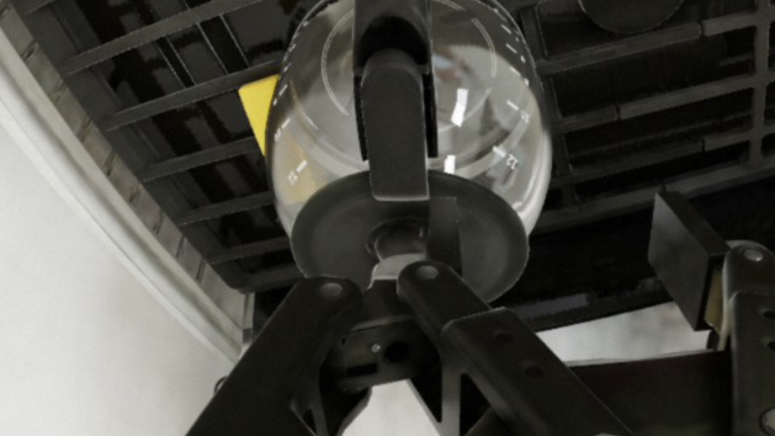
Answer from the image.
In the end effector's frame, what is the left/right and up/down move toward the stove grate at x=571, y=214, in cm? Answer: It's 7.2cm to the right and 12.5cm down.
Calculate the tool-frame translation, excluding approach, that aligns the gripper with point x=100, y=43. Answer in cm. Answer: Shift 26.4cm to the left and 2.0cm up.
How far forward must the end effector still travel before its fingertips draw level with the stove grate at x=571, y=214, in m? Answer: 0.270m ahead.
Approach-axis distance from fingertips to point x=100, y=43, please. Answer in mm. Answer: 234mm ahead.
